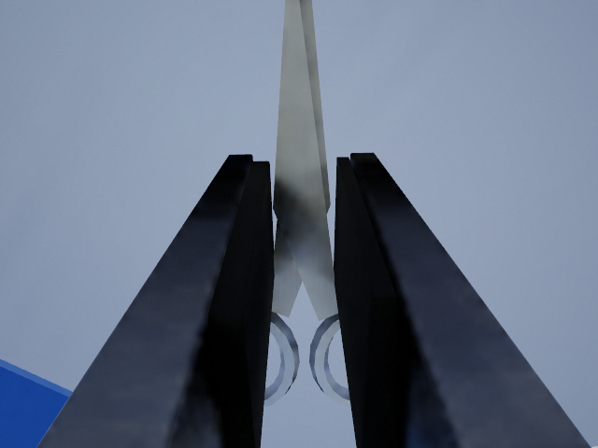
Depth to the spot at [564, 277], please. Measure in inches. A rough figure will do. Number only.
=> 3
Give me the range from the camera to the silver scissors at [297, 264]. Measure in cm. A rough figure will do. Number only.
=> 8
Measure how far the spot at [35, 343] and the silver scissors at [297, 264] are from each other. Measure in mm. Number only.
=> 63
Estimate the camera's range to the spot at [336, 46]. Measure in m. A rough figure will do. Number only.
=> 0.07
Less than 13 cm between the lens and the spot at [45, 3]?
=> Yes.
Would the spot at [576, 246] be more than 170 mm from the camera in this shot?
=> No.
